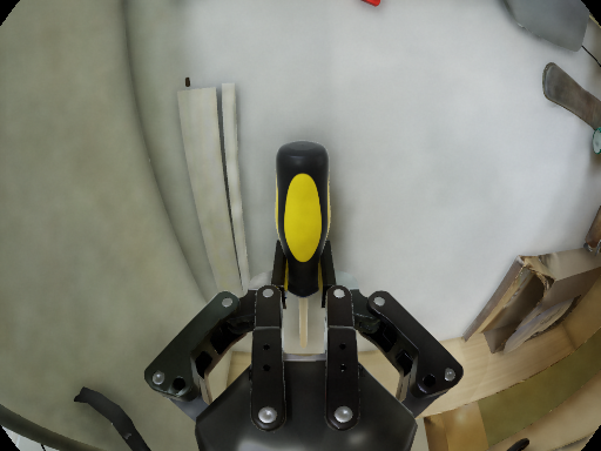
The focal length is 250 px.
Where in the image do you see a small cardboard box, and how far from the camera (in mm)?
[538, 307], 164 mm

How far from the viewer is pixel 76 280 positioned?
0.07 metres

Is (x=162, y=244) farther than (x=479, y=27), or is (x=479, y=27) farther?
(x=162, y=244)

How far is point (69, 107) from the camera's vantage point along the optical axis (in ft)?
0.20

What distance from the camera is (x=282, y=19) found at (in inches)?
3.39

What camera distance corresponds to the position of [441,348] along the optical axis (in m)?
0.09

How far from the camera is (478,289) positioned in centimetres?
20.1

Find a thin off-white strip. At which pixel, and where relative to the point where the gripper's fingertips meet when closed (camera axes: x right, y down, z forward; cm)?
[230,100], offset (-3.5, -7.7, -5.0)

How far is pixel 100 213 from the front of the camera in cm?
8.9

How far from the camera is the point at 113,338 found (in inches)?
3.48

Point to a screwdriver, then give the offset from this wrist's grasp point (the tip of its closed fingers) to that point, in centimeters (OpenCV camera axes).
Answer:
(299, 181), offset (-0.2, -3.4, -5.6)

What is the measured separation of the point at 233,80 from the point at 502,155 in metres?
0.17

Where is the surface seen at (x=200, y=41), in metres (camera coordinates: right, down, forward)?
(-0.049, -0.089, 0.091)

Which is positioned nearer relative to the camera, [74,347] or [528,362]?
[74,347]

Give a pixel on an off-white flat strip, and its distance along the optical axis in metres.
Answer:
(213, 177), 0.131 metres

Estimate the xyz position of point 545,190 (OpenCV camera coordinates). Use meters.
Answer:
(0.201, -0.028, 0.132)

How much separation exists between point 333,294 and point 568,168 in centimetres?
22.6

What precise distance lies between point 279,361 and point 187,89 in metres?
0.13

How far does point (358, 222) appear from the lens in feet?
0.51

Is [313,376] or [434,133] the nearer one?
[313,376]

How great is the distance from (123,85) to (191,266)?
138mm
